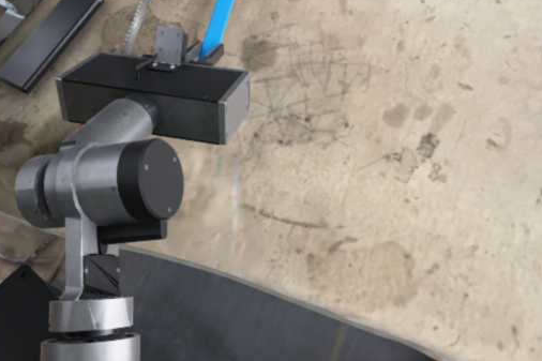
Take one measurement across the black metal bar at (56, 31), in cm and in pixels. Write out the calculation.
Real span ≈ 4.7 cm
Opposite edges: (42, 19), (70, 43)
Span in the image = √((70 - 42)² + (43 - 19)²) = 37 px
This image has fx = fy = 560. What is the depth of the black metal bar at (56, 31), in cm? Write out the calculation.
Depth = focal length · real span / span in the image = 560 · 4.7 / 37 = 71.1 cm
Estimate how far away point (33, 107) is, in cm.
67.3
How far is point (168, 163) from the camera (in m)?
0.37
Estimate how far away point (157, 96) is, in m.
0.49
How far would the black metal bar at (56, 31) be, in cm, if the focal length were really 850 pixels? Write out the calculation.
Depth = focal length · real span / span in the image = 850 · 4.7 / 37 = 108.0 cm
